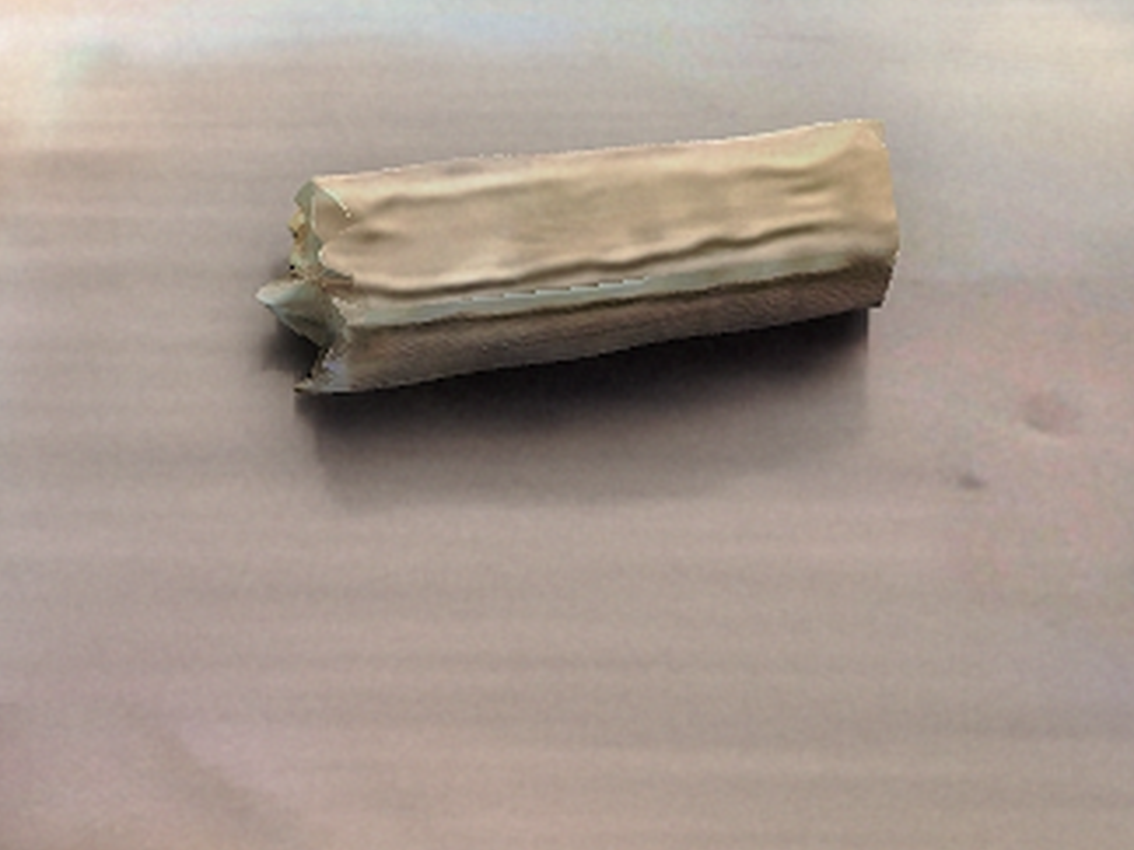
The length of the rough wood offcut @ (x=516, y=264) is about 6.1 centimetres.
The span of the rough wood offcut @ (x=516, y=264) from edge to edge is 2.0 centimetres.
